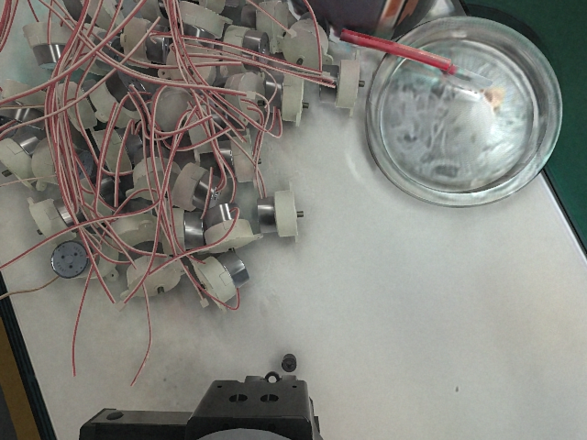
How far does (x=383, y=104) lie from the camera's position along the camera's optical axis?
0.225m

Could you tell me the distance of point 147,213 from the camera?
204mm

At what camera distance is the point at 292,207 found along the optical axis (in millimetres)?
190

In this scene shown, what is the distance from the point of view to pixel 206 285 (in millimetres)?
195

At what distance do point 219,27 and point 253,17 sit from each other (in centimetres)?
2.6

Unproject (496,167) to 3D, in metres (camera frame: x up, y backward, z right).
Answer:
(0.038, -0.220, 0.145)

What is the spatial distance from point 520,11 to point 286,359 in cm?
31.4

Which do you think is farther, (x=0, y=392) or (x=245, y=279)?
(x=0, y=392)

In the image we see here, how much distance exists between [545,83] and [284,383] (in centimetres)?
25.8

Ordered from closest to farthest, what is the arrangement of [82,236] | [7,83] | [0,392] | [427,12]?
[82,236] → [7,83] → [427,12] → [0,392]

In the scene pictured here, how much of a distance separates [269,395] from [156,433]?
3.9 centimetres

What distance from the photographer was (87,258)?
0.194 meters

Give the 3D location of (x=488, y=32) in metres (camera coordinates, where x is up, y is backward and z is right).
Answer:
(0.134, -0.219, 0.139)

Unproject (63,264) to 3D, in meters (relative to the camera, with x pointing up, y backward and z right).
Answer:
(-0.028, -0.194, -0.145)

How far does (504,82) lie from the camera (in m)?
0.226

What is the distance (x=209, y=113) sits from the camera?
17.1cm

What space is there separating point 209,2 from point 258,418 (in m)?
0.238

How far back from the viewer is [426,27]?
0.220 meters

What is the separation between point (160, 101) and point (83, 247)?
106 millimetres

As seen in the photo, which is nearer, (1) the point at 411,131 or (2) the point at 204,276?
(2) the point at 204,276

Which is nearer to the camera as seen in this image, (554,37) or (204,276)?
(204,276)

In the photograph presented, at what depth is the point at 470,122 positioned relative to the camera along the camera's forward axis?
0.733 feet

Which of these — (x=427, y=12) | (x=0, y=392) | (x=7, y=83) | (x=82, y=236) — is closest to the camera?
(x=82, y=236)
